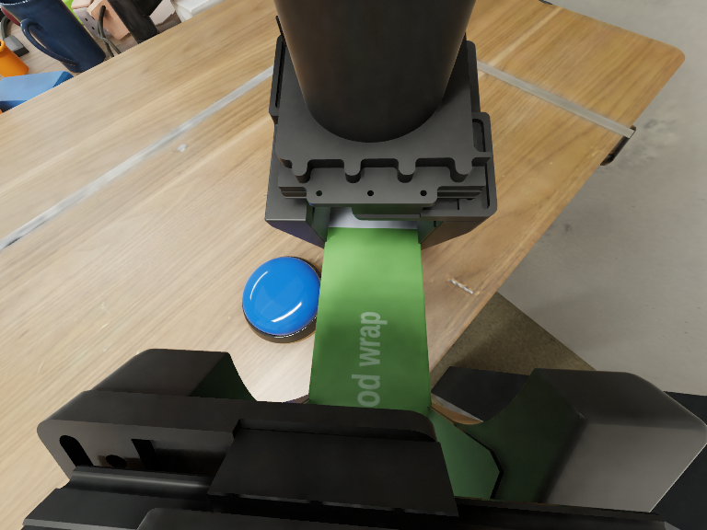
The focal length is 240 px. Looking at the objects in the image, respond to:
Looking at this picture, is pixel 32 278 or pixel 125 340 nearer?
pixel 125 340

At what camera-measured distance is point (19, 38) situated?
55.3 centimetres

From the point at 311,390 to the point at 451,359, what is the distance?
1.088 meters

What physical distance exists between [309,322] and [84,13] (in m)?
0.843

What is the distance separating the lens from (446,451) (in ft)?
0.283

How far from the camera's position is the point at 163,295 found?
10.11 inches

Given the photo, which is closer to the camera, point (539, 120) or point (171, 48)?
point (539, 120)

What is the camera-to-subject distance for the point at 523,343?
1047 millimetres

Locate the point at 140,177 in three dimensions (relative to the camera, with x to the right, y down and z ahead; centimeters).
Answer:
(-29.0, -11.9, 32.0)

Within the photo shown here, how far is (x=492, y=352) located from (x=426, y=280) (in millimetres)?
1023

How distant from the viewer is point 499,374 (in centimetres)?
63.6

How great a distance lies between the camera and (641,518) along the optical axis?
1.17 inches

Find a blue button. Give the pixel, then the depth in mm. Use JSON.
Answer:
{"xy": [272, 294], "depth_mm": 209}

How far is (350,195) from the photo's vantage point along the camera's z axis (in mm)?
91

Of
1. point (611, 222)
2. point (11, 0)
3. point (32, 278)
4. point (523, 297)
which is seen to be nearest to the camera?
point (32, 278)

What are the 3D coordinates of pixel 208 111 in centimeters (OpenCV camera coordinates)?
(-22.3, -23.5, 36.1)

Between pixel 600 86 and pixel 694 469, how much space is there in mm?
473

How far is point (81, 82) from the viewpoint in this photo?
0.403 m
